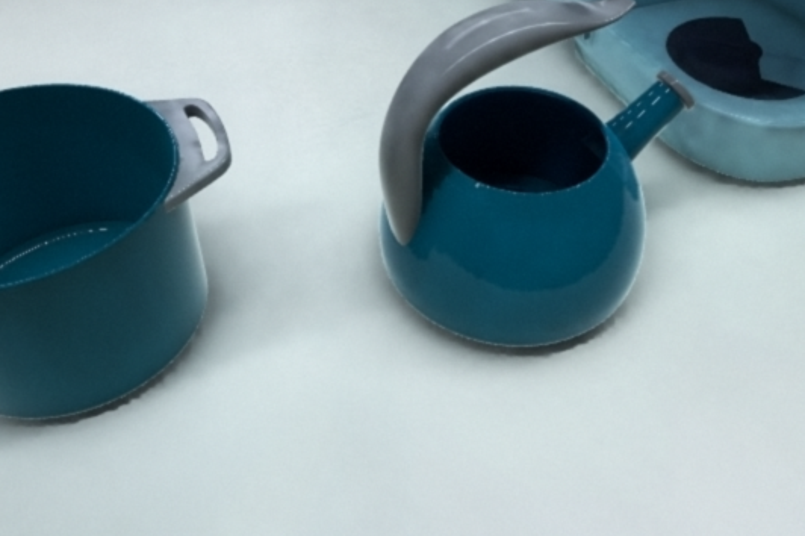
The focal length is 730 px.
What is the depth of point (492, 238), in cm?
27.7
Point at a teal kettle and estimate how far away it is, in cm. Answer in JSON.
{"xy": [516, 215], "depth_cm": 27.5}
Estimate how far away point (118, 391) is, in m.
0.278
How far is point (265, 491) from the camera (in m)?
0.261
